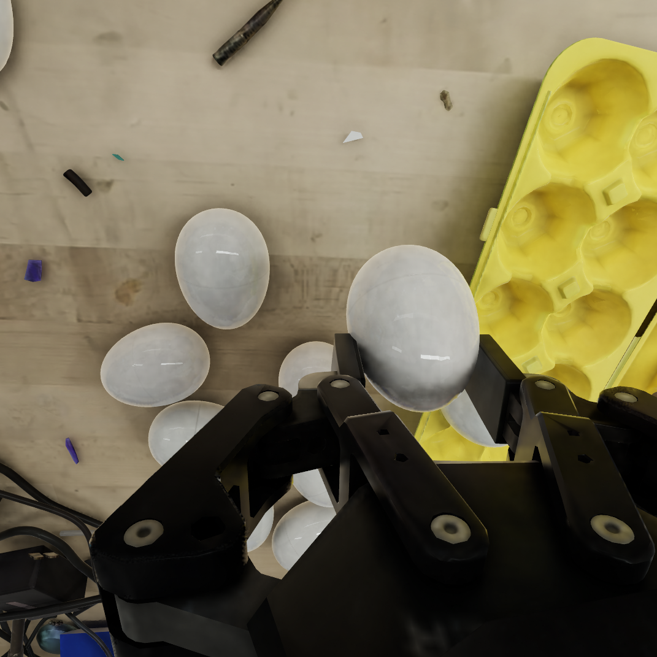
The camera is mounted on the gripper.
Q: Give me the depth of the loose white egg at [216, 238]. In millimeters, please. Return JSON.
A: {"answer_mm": 214}
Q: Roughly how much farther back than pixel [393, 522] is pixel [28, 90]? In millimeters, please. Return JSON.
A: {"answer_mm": 141}
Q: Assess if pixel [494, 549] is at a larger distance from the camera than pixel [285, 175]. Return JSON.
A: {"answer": false}
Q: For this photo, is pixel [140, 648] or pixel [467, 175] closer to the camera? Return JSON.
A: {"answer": "pixel [140, 648]"}
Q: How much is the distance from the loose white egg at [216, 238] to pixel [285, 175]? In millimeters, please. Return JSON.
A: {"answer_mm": 53}
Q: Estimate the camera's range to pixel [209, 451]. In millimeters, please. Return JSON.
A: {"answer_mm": 96}
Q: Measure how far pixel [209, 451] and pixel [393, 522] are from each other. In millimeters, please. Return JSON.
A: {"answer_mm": 40}
